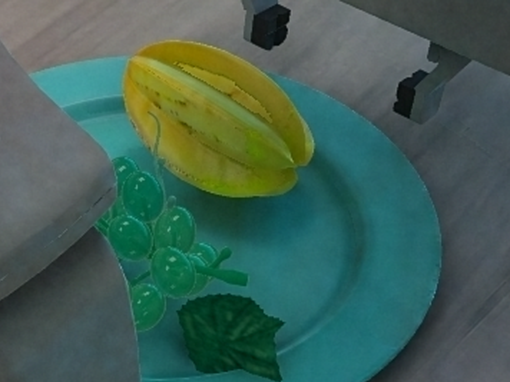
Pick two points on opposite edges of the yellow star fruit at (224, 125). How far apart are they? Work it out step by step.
Real size ≈ 9.3 cm
Opposite edges: (123, 75), (305, 165)
Size in pixels = √((305 - 123)² + (165 - 75)²) = 203 px
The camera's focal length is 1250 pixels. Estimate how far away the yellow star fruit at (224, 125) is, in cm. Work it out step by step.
Distance = focal length · real size / size in pixels = 1250 · 9.3 / 203 = 57.3 cm
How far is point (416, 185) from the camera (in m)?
0.561
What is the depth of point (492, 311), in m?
0.528
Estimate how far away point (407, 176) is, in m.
0.565
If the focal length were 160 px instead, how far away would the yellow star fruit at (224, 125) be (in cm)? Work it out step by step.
Distance = focal length · real size / size in pixels = 160 · 9.3 / 203 = 7.3 cm
